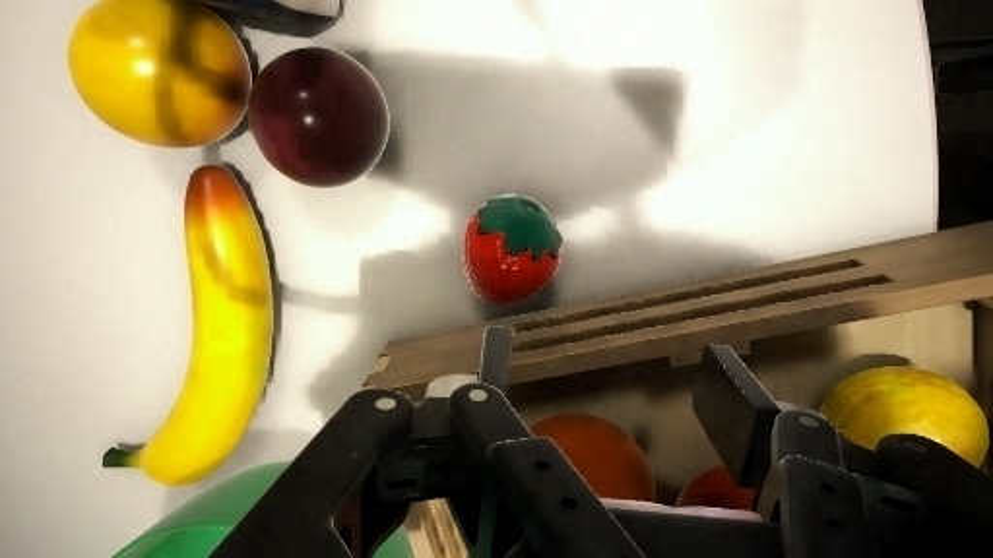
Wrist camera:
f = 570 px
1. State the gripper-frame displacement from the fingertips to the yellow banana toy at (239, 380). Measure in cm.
Left: 15.2 cm, down: 5.2 cm and forward: 7.7 cm.
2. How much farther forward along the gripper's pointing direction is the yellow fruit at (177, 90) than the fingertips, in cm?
6.0 cm.
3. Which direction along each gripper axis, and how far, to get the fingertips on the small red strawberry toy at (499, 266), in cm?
Left: 3.2 cm, up: 0.9 cm and forward: 6.0 cm.
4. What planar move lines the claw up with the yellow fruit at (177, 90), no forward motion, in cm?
Left: 14.8 cm and up: 7.5 cm.
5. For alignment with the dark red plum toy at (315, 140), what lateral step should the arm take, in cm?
Left: 9.9 cm.
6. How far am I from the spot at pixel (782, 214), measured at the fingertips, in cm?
14.1 cm.
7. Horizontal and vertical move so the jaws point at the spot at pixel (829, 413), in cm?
Right: 11.5 cm and down: 6.2 cm.
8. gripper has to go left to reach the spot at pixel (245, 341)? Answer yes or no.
Yes.
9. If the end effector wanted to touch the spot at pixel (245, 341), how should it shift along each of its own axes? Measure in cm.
Left: 14.7 cm, down: 3.3 cm and forward: 7.8 cm.
